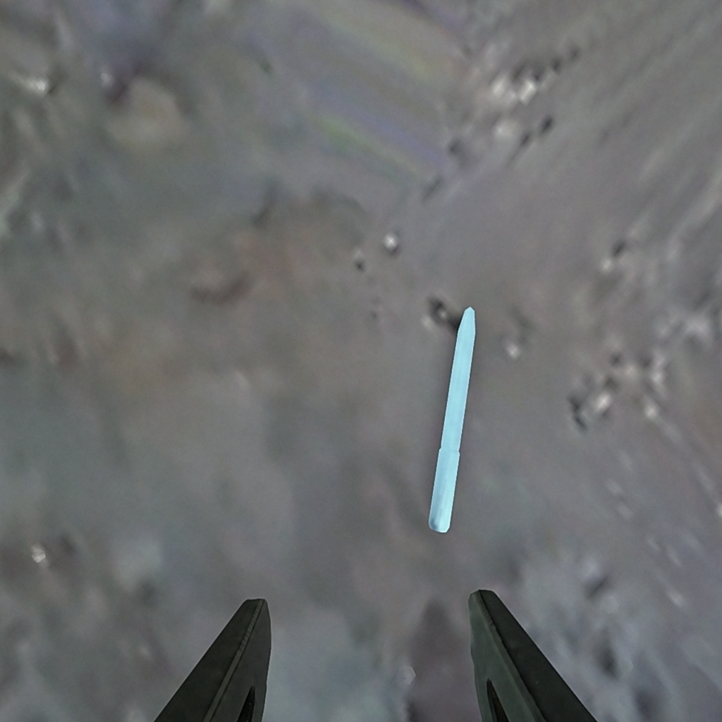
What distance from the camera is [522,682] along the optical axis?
0.061 m

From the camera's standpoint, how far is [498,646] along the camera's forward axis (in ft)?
0.224

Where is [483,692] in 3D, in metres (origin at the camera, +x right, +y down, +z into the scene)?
(0.025, 0.067, 0.077)

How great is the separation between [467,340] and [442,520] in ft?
0.275

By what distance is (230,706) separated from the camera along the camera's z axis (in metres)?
0.063

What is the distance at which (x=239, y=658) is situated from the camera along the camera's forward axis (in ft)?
0.221

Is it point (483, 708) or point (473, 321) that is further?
point (473, 321)

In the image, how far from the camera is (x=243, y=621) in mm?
77

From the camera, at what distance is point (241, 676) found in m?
0.067

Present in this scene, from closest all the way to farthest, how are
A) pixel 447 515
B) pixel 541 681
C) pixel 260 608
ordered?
pixel 541 681
pixel 260 608
pixel 447 515

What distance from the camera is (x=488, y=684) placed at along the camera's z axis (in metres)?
0.075

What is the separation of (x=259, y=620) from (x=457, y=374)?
5.17 inches

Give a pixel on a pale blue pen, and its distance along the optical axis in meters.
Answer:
(467, 338), 0.183 meters

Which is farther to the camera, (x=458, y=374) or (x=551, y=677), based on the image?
(x=458, y=374)

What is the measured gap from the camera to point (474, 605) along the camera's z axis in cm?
8.3

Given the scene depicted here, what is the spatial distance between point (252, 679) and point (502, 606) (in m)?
0.052

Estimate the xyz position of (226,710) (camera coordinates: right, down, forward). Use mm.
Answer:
(-21, 56, 61)
